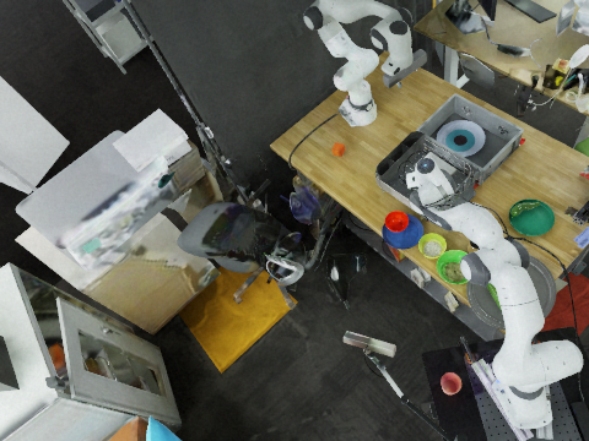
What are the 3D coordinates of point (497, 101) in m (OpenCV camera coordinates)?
(1.438, -0.847, 3.346)

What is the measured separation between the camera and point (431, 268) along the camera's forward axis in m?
2.092

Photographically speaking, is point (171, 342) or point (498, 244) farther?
point (171, 342)

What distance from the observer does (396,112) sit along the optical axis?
2556 millimetres

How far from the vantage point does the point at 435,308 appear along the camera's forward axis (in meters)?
2.759

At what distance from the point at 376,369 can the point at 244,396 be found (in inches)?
30.92

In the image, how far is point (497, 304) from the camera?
6.324ft

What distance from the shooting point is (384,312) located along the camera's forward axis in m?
2.816

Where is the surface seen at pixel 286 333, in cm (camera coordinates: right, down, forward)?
(-4.9, 69.7, 290.0)

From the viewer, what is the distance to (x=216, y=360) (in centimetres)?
292.5

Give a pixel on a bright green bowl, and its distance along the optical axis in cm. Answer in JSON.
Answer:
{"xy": [457, 256], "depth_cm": 205.5}

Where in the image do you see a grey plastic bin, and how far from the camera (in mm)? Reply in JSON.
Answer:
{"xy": [497, 131], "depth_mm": 2307}

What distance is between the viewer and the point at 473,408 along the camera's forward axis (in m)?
1.788

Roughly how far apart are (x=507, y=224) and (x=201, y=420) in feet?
6.569

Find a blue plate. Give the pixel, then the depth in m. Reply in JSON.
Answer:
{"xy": [414, 233], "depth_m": 2.190}

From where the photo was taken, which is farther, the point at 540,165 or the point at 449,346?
the point at 449,346

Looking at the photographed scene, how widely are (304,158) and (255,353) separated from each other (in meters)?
1.231

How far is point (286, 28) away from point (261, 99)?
1.215 ft

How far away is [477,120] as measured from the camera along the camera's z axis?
7.749 feet

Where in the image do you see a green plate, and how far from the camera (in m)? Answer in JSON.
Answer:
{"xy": [544, 221], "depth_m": 2.069}

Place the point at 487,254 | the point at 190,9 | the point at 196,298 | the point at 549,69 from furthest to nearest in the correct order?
the point at 196,298
the point at 549,69
the point at 190,9
the point at 487,254
